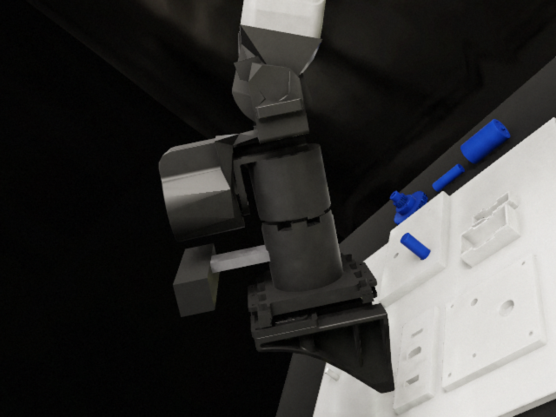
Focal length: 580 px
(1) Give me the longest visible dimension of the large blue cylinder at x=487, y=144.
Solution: Approximately 6.4 centimeters
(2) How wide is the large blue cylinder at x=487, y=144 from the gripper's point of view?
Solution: Approximately 3.3 centimeters
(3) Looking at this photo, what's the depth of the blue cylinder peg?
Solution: Approximately 70.8 centimeters
